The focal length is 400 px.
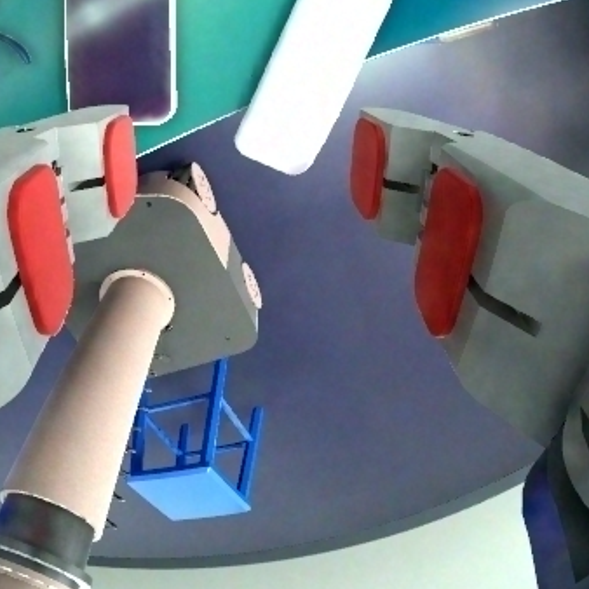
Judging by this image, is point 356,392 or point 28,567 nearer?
point 28,567

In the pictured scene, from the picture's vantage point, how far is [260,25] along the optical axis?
213 millimetres

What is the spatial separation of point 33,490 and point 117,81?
1.650 feet

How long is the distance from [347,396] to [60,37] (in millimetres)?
1513

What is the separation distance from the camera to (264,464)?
1.769 m

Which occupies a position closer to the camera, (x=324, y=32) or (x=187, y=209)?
(x=324, y=32)

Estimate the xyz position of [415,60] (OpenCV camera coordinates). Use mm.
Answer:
(342, -601, 906)

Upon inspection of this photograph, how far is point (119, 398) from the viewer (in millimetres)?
621

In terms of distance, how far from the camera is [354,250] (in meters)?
1.196

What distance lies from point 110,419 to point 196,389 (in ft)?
2.955

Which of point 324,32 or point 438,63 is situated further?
point 438,63

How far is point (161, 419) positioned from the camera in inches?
61.09

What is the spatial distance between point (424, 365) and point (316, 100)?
141.9 cm

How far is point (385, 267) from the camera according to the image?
1242 millimetres

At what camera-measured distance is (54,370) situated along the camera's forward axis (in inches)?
54.56

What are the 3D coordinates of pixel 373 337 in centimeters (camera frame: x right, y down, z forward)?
(27.6, 15.4, 139.2)

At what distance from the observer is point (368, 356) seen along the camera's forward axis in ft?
4.724

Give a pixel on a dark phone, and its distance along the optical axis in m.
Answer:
(129,60), 0.206 m
